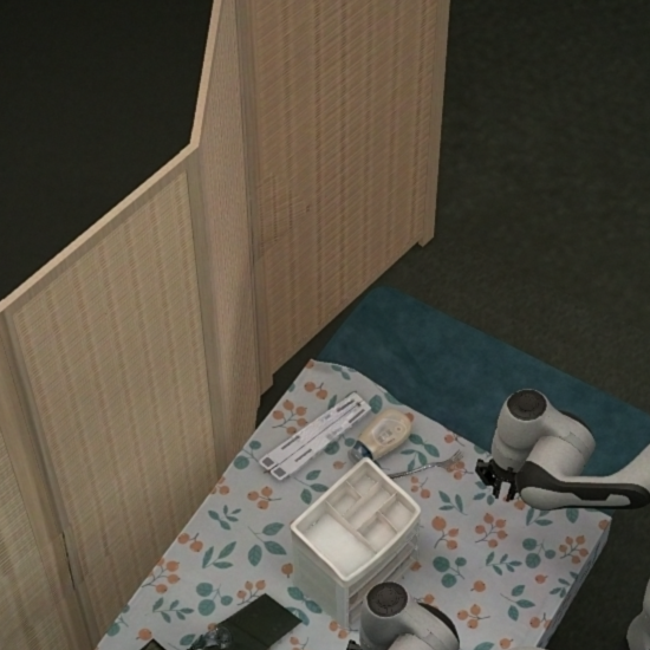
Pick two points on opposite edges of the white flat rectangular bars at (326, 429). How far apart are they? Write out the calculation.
Real size ≈ 26.2 cm
Edges: (270, 470), (366, 402)
Size in the image = √((366 − 270)² + (470 − 402)²) = 118 px
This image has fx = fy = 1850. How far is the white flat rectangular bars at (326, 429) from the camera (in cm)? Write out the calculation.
Distance from the camera = focal length × real size / size in the image = 1850 × 26.2 / 118 = 410.8 cm
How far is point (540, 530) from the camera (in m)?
3.878
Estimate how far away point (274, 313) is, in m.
4.656
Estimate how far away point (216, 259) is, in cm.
360.4
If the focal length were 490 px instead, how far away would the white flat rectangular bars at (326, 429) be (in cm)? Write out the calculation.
Distance from the camera = focal length × real size / size in the image = 490 × 26.2 / 118 = 108.8 cm
